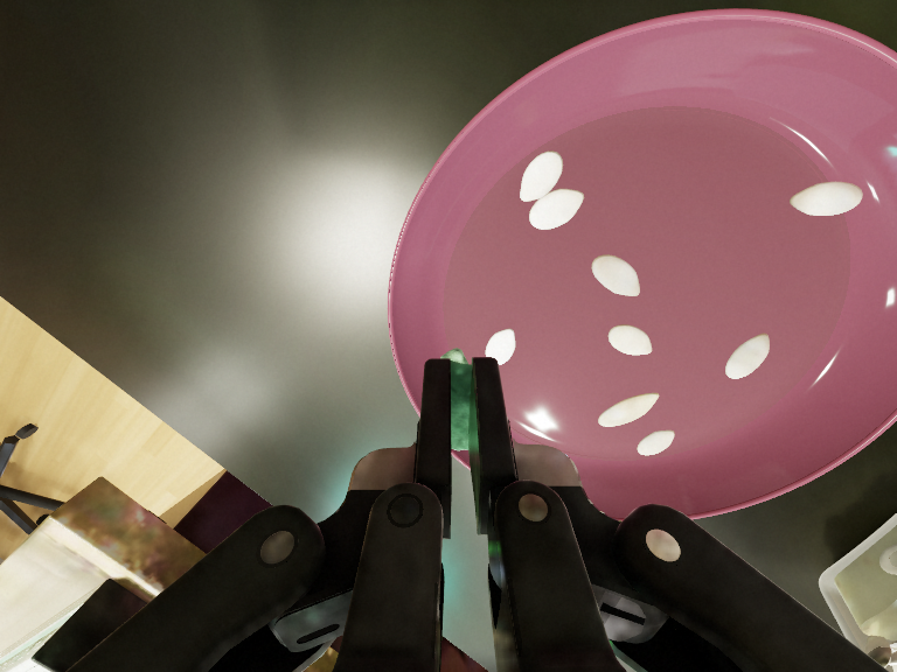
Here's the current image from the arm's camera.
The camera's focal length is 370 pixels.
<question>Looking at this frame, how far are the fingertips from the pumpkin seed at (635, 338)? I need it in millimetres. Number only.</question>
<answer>85</answer>
